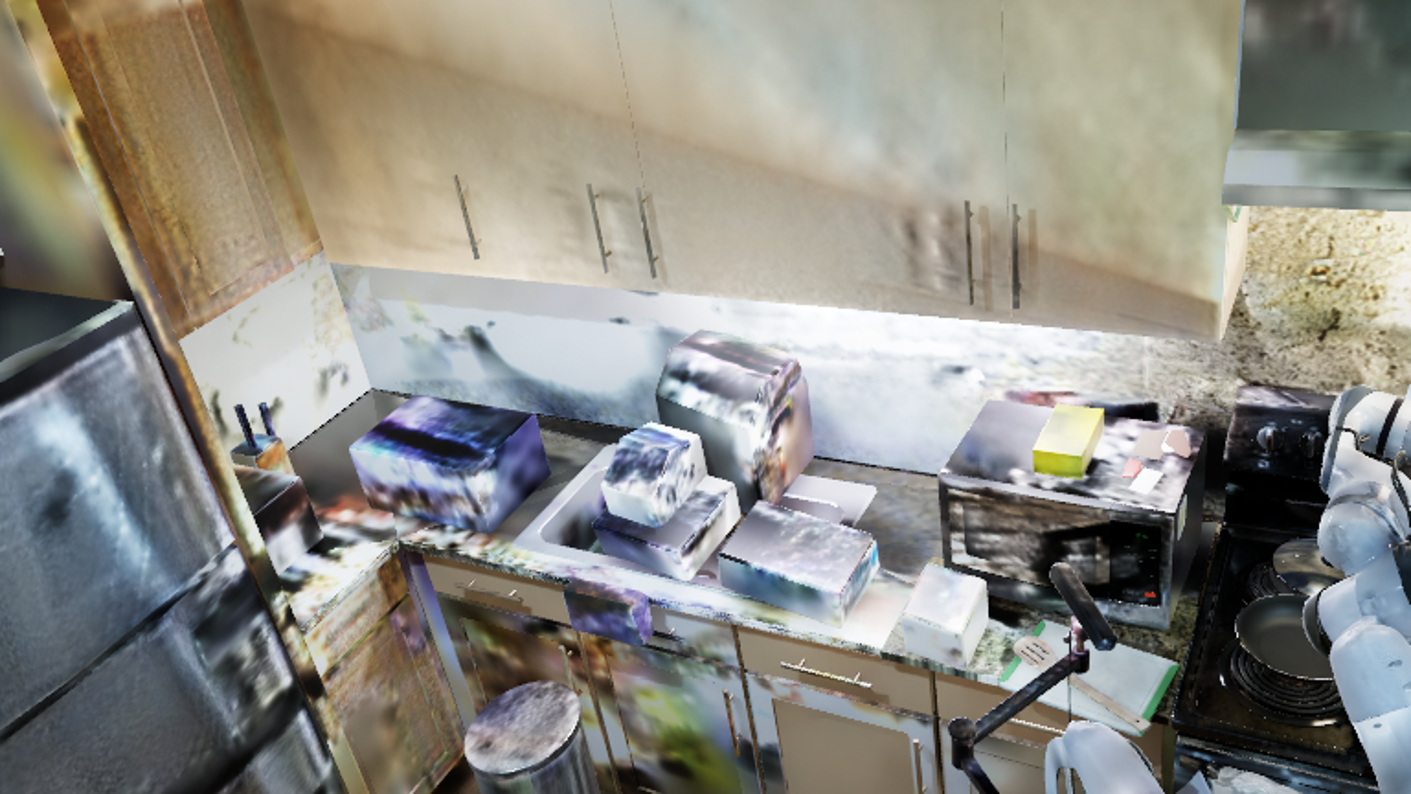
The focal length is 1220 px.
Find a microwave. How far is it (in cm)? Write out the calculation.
Pixel: (1046, 519)
Edge pixels: (939, 494), (1201, 532)
Size in the image = √((1201 − 939)² + (532 − 494)²) = 265 px
True size ≈ 52.0 cm
Distance = focal length × true size ÷ size in the image = 1220 × 52.0 ÷ 265 = 239.4 cm
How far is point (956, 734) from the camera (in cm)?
178.8
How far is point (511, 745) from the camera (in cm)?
258.1
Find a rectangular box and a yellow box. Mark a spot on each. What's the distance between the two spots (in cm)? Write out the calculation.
Rectangular box: at (485, 482), depth ≈ 290.3 cm
Yellow box: at (1083, 425), depth ≈ 235.6 cm
Difference across the image ≈ 125.7 cm
Depth difference = 290.3 − 235.6 = 54.7 cm
Total distance = √(difference across the image² + depth difference²) = √(125.7² + 54.7²) = 137.1 cm
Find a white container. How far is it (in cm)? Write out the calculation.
Pixel: (937, 611)
Edge pixels: (929, 659), (960, 571)
Size in the image = √((960 − 929)² + (659 − 571)²) = 93 px
True size ≈ 18.1 cm
Distance = focal length × true size ÷ size in the image = 1220 × 18.1 ÷ 93 = 237.4 cm
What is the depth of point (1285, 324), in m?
2.312
